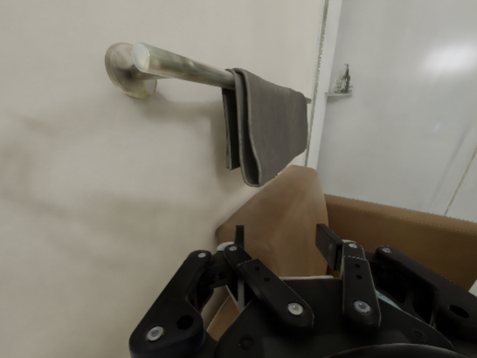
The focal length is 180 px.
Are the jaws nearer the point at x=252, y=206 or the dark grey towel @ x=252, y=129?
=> The dark grey towel @ x=252, y=129
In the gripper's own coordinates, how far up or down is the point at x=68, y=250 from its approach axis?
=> Down: 1.8 centimeters
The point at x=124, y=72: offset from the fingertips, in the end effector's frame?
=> Left: 14.7 centimeters / up: 14.6 centimeters / forward: 5.3 centimeters
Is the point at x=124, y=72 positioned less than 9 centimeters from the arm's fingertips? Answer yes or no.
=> No
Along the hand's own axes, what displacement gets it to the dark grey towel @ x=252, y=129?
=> Left: 1.9 centimeters / up: 9.8 centimeters / forward: 11.3 centimeters
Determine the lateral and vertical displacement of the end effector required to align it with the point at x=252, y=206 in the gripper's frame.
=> Left: 1.2 centimeters / down: 7.2 centimeters
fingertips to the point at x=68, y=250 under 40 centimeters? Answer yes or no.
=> Yes
